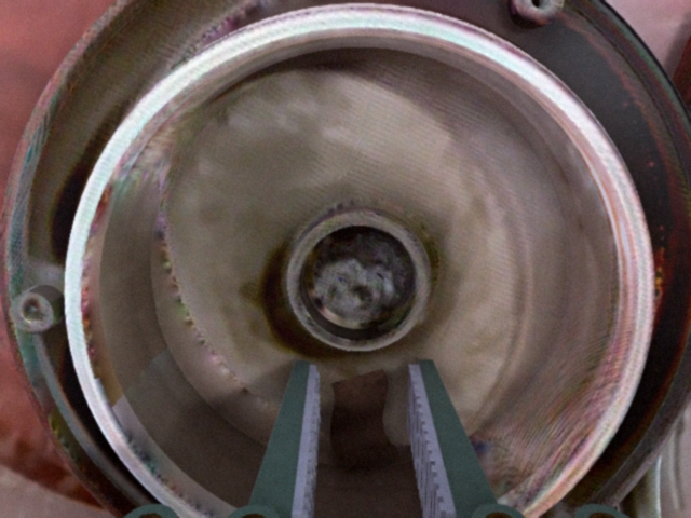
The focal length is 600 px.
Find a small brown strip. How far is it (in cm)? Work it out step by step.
Position in the image: (351, 434)
Opposite edges: (353, 377), (367, 462)
Span in the image = √((367 − 353)² + (462 − 377)²) = 86 px
Actual span ≈ 2.9 cm
Distance = focal length × actual span / span in the image = 600 × 2.9 / 86 = 20.2 cm
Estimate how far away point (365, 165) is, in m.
0.179
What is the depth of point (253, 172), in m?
0.180
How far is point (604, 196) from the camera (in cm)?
15.0
